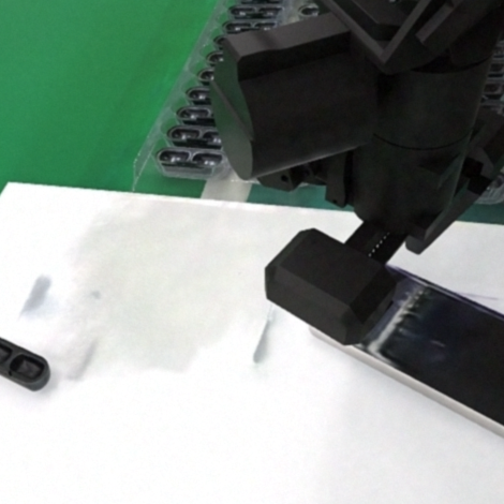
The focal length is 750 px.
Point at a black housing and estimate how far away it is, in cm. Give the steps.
Pixel: (27, 365)
Edge pixels: (4, 377), (19, 346)
Span in the image = √((19 - 4)² + (377 - 346)²) = 34 px
True span ≈ 2.5 cm
Distance from the camera = focal length · true span / span in the image = 750 · 2.5 / 34 = 55.1 cm
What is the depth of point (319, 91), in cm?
33.0
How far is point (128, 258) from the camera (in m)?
0.609
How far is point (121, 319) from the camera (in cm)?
56.7
